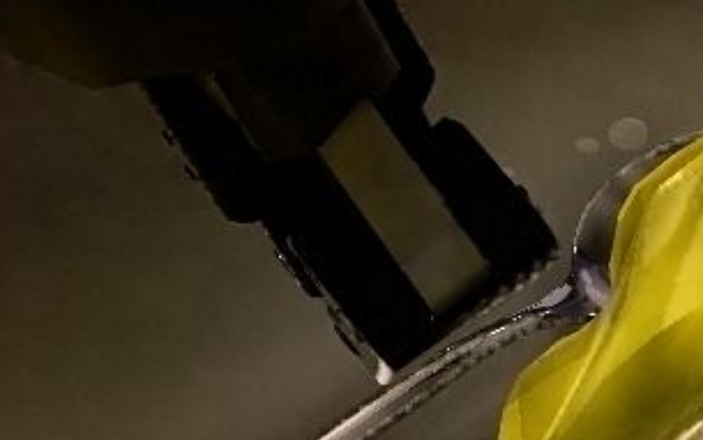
Estimate the camera's range to the surface at (x=44, y=335). In cm, please. A rough figure will do. Just the number.
75

What's the distance from my viewpoint to the surface at (x=482, y=247) (cm)? A rough figure will do. Just the number.
55

From this vantage point, how far off is the surface at (x=372, y=293) (cm)? A rough figure will do. Just the number.
55

Find the distance between the surface at (x=473, y=210) and the camera. In cm, please. A rough figure will do. Just the number.
55

is the surface at (x=233, y=164) closer than 40 centimetres to the camera
no

Where along the depth axis is the surface at (x=395, y=33), counting from the camera (cm)? A rough figure will do. Just the number.
58

Can you measure the surface at (x=44, y=335) to the surface at (x=473, y=210) (cm)? A rough figure will do. Just the number.
22

Is the gap between the camera and the surface at (x=381, y=160) smaller than 100 centimetres?
yes

